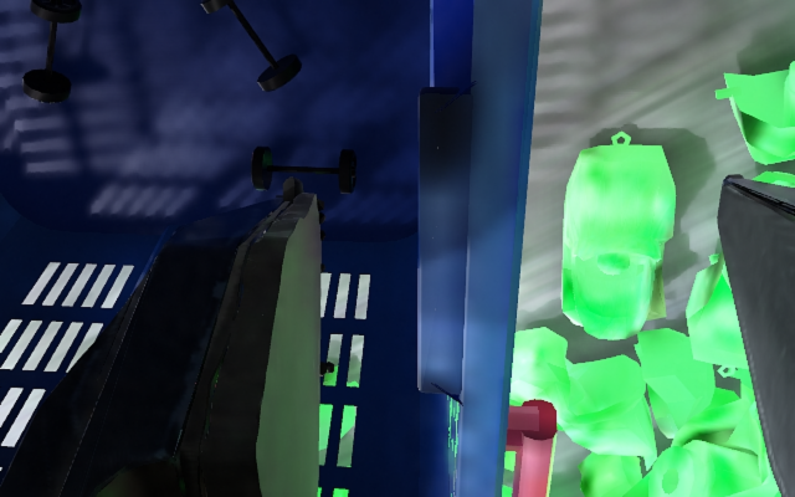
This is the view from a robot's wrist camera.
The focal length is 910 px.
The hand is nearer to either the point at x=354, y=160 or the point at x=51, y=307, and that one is the point at x=354, y=160.
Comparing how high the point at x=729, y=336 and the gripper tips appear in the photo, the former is lower.
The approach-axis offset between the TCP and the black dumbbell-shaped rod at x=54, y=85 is 13.6 cm.
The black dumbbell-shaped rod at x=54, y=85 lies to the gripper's left.
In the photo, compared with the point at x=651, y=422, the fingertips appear higher.
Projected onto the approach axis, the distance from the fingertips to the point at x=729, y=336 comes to 11.6 cm.
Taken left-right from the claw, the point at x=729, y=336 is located 8.1 cm right.
